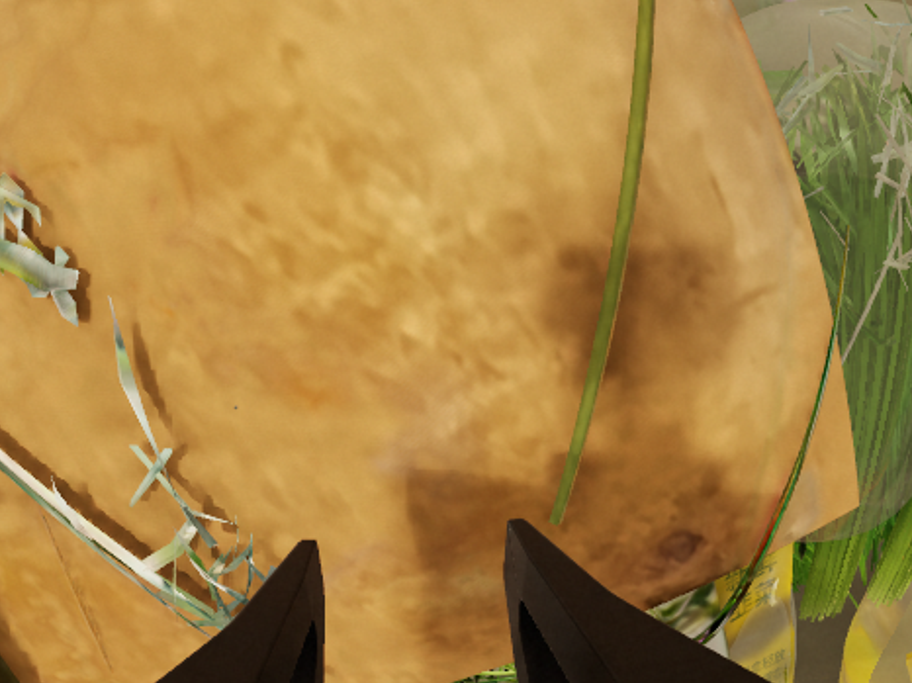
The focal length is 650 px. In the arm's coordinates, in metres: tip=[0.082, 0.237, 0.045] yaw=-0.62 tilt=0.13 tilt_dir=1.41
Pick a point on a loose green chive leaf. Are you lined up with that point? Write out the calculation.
Loose green chive leaf: at (644, 18)
Where the gripper would land: (415, 425)
Offset right in the picture ~ 0.056 m
Offset up in the picture ~ 0.100 m
Picture right, in the arm's axes = (cos(yaw), sin(yaw)) = (cos(-0.62), sin(-0.62)) = (0.814, -0.581)
Picture up, in the arm's axes = (-sin(yaw), cos(yaw)) = (0.581, 0.814)
Move = offset right * picture right + offset up * picture up = 0.056 * (0.814, -0.581) + 0.100 * (0.581, 0.814) = (0.104, 0.049) m
New position = tip + move = (0.082, 0.237) + (0.104, 0.049) = (0.186, 0.286) m
Length of the move = sqrt(0.104**2 + 0.049**2) = 0.115 m
Lined up (within 0.02 m)? 0.115 >= 0.02, so no
